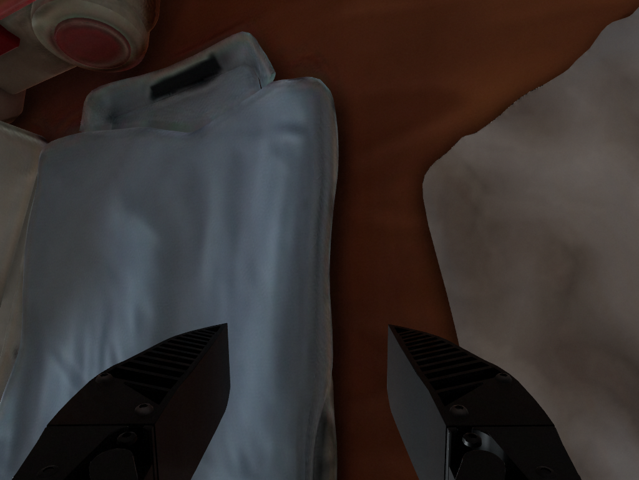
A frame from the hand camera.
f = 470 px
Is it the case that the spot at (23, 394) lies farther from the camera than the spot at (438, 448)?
Yep.
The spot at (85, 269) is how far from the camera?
26.8 centimetres.
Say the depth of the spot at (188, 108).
30.1 centimetres.
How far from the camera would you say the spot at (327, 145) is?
23.8 centimetres.
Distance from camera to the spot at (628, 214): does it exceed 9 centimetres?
Yep.
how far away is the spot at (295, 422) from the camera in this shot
19.3 centimetres.
